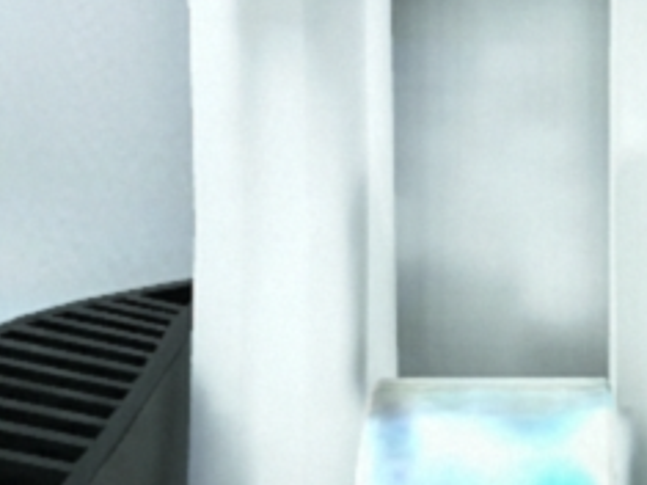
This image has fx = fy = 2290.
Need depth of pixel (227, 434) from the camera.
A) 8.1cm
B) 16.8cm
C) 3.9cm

B)

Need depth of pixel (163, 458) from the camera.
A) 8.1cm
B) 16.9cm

B)

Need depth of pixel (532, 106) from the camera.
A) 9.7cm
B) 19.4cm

B)

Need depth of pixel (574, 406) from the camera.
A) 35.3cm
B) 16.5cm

B)

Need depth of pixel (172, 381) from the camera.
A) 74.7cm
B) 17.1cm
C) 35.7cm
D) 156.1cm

B)

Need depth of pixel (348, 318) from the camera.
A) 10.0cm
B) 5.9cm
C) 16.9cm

C)

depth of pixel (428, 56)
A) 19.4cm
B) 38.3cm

A)

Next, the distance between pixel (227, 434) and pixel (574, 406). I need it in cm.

2.5cm.

